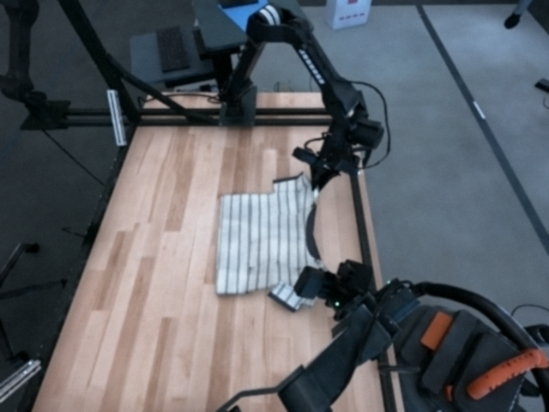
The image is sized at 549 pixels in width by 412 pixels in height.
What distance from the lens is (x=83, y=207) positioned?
172.3cm

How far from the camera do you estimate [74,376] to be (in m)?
0.616

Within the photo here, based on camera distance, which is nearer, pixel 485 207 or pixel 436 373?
pixel 436 373

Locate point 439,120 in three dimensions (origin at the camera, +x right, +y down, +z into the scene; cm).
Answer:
(119.5, -61.8, 205.0)

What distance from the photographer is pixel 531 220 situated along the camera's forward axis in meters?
1.623

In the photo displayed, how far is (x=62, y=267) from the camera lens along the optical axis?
1529 millimetres

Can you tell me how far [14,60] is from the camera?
0.875 m

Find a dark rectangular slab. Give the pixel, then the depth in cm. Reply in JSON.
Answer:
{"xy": [174, 44], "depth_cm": 152.8}

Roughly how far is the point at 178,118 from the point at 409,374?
1.127 meters

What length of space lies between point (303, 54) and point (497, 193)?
171.9cm

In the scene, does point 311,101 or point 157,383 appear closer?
point 157,383

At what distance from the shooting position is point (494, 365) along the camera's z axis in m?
0.790

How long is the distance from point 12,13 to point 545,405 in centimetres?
190.6

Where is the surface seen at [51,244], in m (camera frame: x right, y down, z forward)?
(-1.263, 0.216, 1.600)

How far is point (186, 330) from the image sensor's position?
66.1cm

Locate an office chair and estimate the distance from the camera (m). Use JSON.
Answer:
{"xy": [21, 360], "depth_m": 1.262}

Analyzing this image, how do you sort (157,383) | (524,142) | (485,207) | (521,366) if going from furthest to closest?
(524,142), (485,207), (521,366), (157,383)

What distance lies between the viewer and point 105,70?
0.823m

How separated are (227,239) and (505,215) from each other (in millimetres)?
1711
